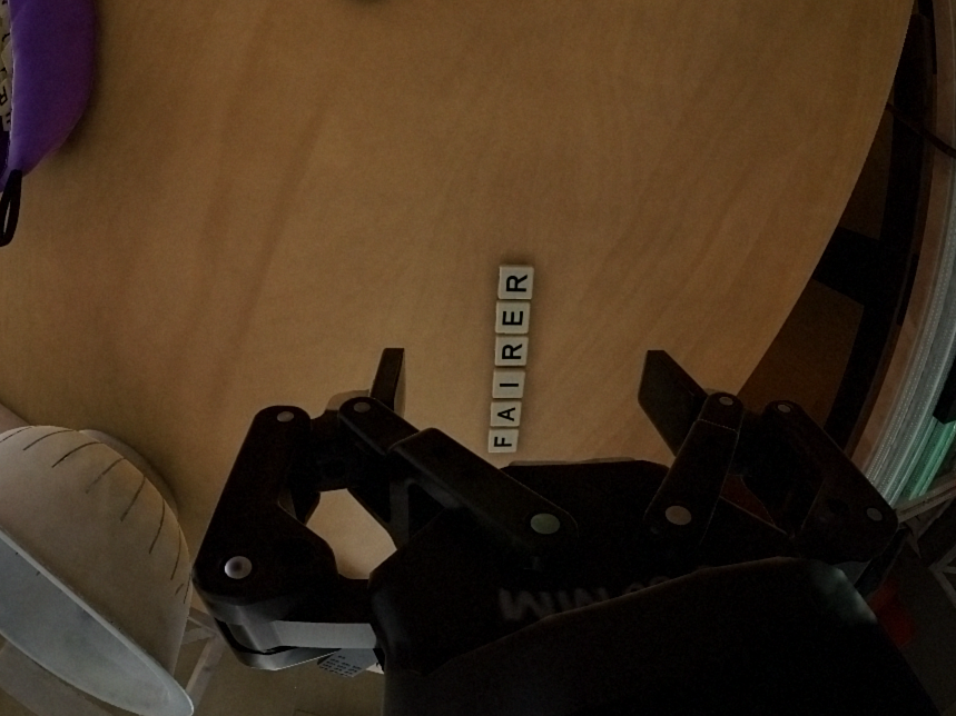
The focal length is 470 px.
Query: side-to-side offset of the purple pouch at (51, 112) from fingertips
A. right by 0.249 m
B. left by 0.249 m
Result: B.
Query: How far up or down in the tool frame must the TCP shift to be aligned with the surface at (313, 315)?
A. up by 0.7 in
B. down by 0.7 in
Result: B.
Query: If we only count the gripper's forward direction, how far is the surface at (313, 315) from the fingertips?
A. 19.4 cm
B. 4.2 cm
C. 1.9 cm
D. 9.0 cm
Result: D.
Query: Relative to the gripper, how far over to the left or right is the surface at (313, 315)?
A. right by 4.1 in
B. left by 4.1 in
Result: B.
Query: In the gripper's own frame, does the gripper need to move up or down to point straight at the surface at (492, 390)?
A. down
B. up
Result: A.
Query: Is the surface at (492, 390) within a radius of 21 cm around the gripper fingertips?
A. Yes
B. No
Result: A.
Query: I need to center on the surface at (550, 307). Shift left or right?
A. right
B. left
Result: A.
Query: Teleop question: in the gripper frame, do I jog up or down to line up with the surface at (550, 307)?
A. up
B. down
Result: B.
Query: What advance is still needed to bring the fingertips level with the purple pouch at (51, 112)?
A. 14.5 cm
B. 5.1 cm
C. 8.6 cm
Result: B.
